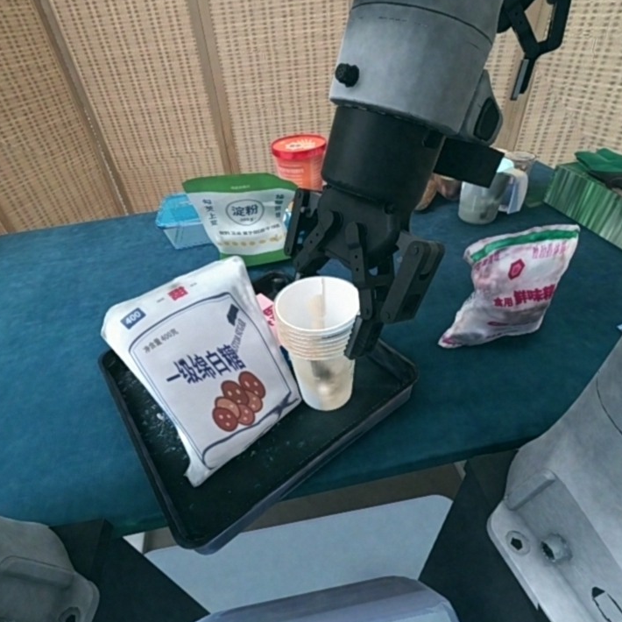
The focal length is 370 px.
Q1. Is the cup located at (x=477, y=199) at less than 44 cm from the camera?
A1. no

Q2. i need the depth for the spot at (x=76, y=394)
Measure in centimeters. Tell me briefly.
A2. The depth at the spot at (x=76, y=394) is 44.7 cm.

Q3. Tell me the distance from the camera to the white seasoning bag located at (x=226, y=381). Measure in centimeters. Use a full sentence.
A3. The distance between the lens and the white seasoning bag located at (x=226, y=381) is 33.9 cm.

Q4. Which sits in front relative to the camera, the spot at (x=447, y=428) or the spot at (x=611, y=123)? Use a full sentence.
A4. Of the spot at (x=447, y=428) and the spot at (x=611, y=123), the lower depth value goes to the spot at (x=447, y=428).

